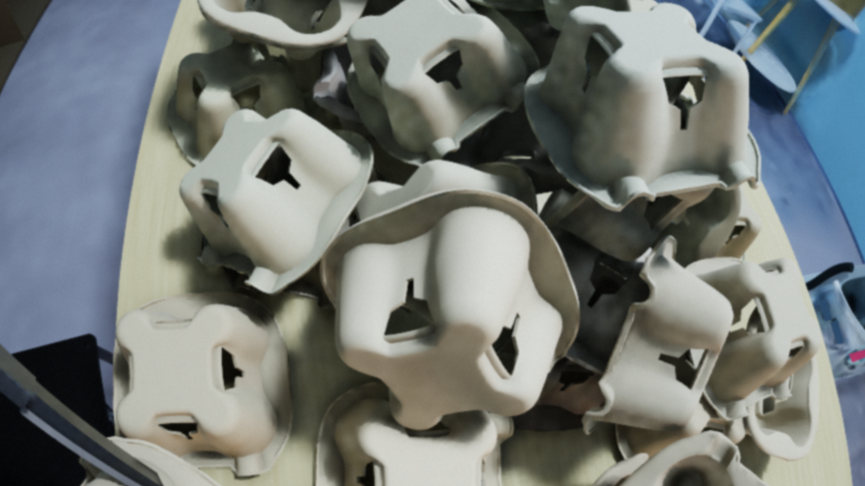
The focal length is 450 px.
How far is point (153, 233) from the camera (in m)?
0.265
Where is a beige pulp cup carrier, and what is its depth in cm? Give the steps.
Pixel: (439, 246)
Edge pixels: (428, 194), (477, 410)
Apparent size = sqrt((477 - 428)^2 + (410 - 194)^2) = 221 px
True size ≈ 8.6 cm
Depth = focal length * true size / apparent size = 450 * 8.6 / 221 = 17.5 cm
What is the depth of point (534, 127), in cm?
18.8
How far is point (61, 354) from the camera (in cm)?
57.8
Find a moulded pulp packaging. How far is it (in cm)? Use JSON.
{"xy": [627, 131], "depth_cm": 14.4}
